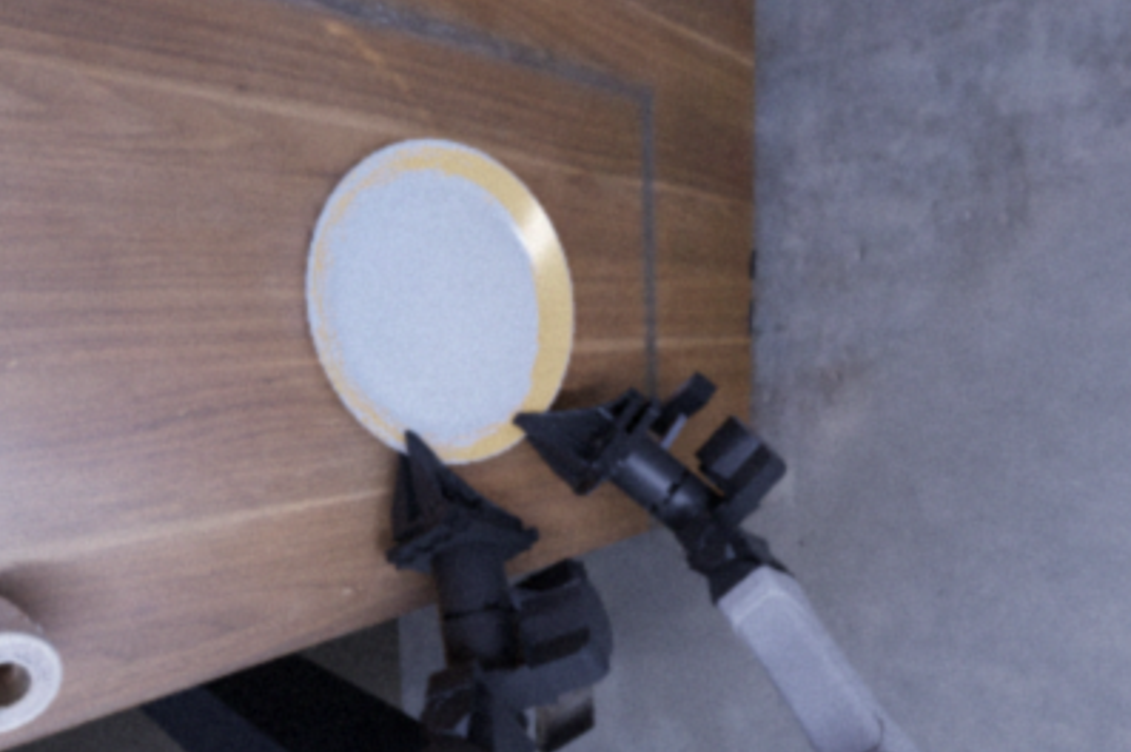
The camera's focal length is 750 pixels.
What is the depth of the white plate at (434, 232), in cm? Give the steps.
Real size ≈ 25.6 cm
Edge pixels: (440, 140), (440, 458)
Size in the image = 458 − 140 = 318 px
Distance = focal length × real size / size in the image = 750 × 25.6 / 318 = 60.4 cm
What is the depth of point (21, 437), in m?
0.433
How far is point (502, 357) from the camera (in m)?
0.676
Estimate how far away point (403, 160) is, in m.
0.583
